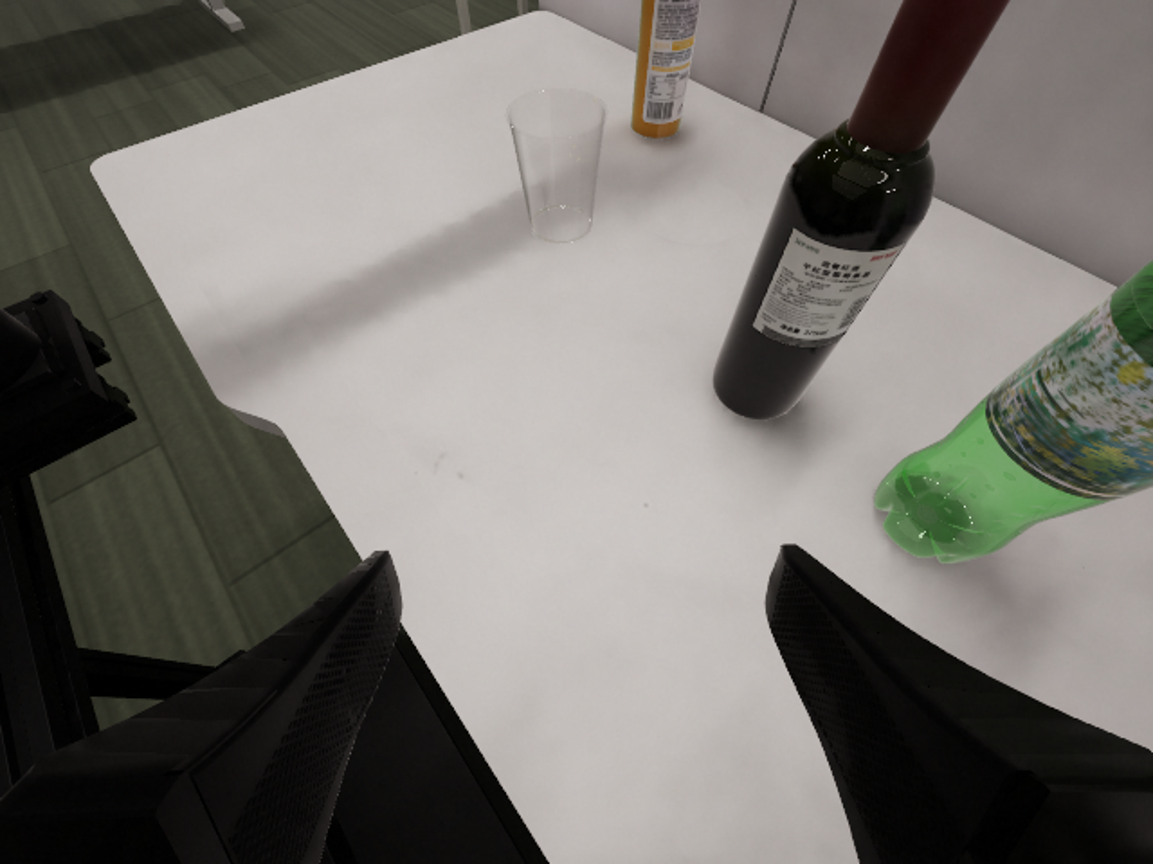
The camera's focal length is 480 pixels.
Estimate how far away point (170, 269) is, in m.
0.404
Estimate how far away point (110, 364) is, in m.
1.316
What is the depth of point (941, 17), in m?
0.149
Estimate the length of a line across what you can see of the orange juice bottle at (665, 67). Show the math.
Real span: about 5.2 cm
Endpoints: (635, 65), (689, 70)
Apparent span = sqrt((689 - 635)^2 + (70 - 65)^2) = 54 px
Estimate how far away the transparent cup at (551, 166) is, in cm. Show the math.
Real span: about 6.2 cm
Endpoints: (518, 166), (599, 166)
Apparent span = 599 - 518 = 81 px
Depth = focal length * real span / apparent span = 480 * 6.2 / 81 = 36.7 cm
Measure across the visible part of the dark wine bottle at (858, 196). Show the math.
Real span: about 5.8 cm
Endpoints: (798, 156), (913, 234)
Apparent span = sqrt((913 - 798)^2 + (234 - 156)^2) = 139 px
